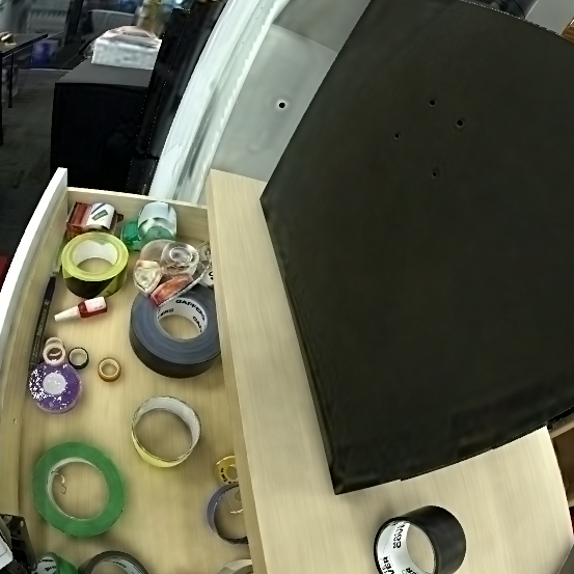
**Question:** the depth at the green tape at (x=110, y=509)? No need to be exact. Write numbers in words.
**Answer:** Eleven inches

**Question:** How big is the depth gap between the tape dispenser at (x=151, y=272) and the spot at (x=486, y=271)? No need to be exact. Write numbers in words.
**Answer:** Eleven inches

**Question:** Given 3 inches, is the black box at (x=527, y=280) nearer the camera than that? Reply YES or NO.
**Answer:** NO

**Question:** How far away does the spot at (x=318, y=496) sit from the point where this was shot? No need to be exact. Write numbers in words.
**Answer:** Eleven inches

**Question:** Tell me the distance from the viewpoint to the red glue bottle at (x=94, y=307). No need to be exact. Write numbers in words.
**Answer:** Seventeen inches

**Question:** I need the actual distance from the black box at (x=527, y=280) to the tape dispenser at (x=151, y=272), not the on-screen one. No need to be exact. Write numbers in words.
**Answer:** Eighteen inches

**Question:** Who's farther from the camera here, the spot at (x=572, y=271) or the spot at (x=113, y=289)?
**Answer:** The spot at (x=113, y=289)

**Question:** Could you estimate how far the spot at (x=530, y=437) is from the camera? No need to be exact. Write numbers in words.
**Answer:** Twenty-one inches

